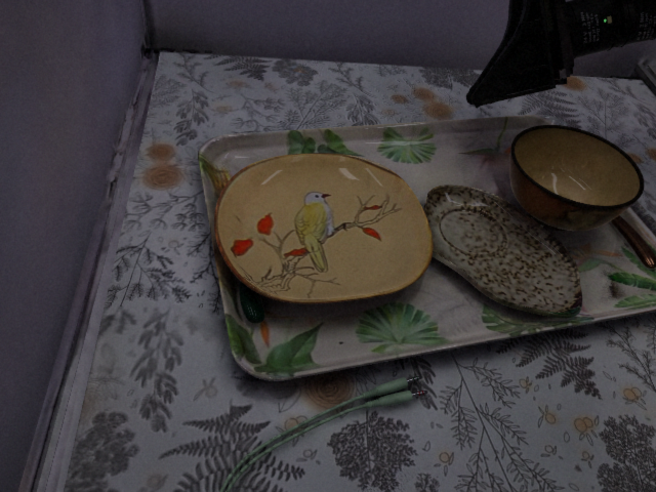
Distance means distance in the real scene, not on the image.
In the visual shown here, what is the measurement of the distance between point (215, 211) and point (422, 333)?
8.33 inches

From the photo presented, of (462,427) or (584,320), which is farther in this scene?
(584,320)

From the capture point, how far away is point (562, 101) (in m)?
0.791

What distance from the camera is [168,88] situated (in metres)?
0.715

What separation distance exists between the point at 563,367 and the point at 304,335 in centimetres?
22.1

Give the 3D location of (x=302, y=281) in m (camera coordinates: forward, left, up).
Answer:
(0.498, 0.021, -0.030)

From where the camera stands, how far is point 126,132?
2.224 ft

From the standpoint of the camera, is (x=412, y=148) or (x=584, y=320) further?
(x=412, y=148)

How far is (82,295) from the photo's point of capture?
20.32 inches

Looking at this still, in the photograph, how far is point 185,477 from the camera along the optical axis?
15.63 inches

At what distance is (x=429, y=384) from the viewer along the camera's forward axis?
0.463m

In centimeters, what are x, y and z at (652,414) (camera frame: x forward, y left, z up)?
(46.2, -26.4, -13.7)

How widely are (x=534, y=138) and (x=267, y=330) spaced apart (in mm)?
353

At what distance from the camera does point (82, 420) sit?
418 millimetres

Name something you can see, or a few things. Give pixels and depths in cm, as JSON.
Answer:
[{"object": "speckled oval dish", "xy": [491, 255], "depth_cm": 55.2}, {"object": "brown utensil", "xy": [634, 237], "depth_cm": 58.8}, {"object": "yellow plate", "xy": [370, 237], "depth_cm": 54.5}, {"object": "bowl", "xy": [574, 198], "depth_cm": 61.5}]

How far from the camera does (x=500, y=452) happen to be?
0.429 meters

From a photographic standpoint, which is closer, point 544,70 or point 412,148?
point 544,70

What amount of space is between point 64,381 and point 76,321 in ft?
0.175
